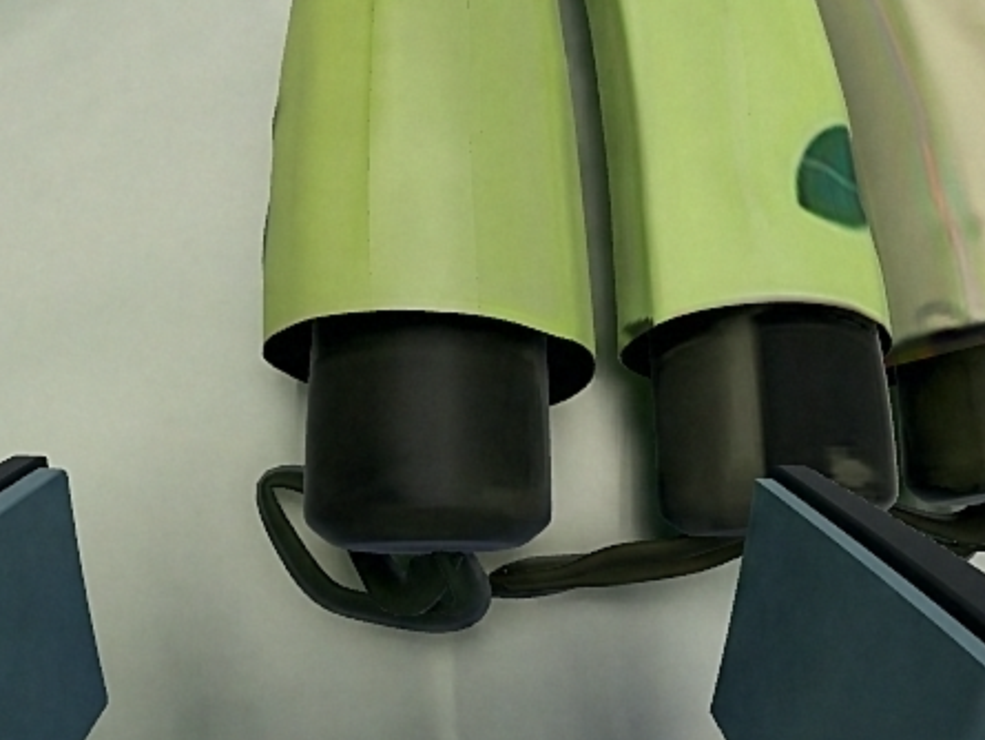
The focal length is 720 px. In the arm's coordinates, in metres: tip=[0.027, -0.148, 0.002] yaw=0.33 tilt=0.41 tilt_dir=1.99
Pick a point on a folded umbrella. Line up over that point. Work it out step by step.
Folded umbrella: at (410, 437)
Going straight down, the gripper lands at: (422, 584)
Error right in the image ≈ 0.000 m
Error up in the image ≈ 0.020 m
Image right, in the arm's axes = (cos(yaw), sin(yaw)) = (cos(0.33), sin(0.33)) = (0.946, 0.324)
Image up, in the arm's axes = (-sin(yaw), cos(yaw)) = (-0.324, 0.946)
Move = error right × image right + error up × image up = 0.000 × (0.946, 0.324) + 0.020 × (-0.324, 0.946) = (-0.006, 0.019) m
Target = tip + move = (0.027, -0.148) + (-0.006, 0.019) = (0.021, -0.129) m
Distance to move = √((-0.006)² + 0.019²) = 0.01992 m
Lined up before the move (within 0.02 m)? 0.01992 < 0.02, so yes
